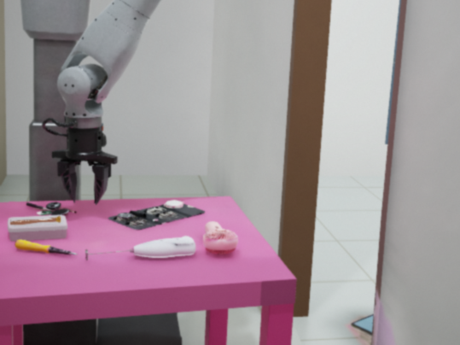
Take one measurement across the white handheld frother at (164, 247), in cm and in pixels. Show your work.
Actual span: about 12.5 cm
Edges: (129, 251), (195, 244)
Span in the image = sqrt((195 - 129)^2 + (251 - 244)^2) = 66 px
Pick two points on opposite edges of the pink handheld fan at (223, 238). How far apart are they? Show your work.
Actual span: about 6.9 cm
Edges: (203, 235), (237, 241)
Span in the image = sqrt((237 - 203)^2 + (241 - 235)^2) = 35 px
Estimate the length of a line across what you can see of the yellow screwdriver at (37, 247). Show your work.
Actual span: about 11.3 cm
Edges: (15, 243), (71, 254)
Span in the image = sqrt((71 - 15)^2 + (254 - 243)^2) = 57 px
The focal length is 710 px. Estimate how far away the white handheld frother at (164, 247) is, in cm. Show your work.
Depth = focal length * actual span / span in the image = 710 * 12.5 / 66 = 134.5 cm
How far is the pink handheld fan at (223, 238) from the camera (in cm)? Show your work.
Depth = focal length * actual span / span in the image = 710 * 6.9 / 35 = 140.0 cm
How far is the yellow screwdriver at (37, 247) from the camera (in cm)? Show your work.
Depth = focal length * actual span / span in the image = 710 * 11.3 / 57 = 140.8 cm
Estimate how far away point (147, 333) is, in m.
1.91
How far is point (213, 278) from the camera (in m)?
1.27
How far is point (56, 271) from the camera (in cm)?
126.2
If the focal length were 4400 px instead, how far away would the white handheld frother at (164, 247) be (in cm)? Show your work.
Depth = focal length * actual span / span in the image = 4400 * 12.5 / 66 = 833.3 cm
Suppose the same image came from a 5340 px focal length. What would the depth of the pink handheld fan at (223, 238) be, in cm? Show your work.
Depth = focal length * actual span / span in the image = 5340 * 6.9 / 35 = 1052.7 cm
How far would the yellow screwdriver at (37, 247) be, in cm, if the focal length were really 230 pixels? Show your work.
Depth = focal length * actual span / span in the image = 230 * 11.3 / 57 = 45.6 cm
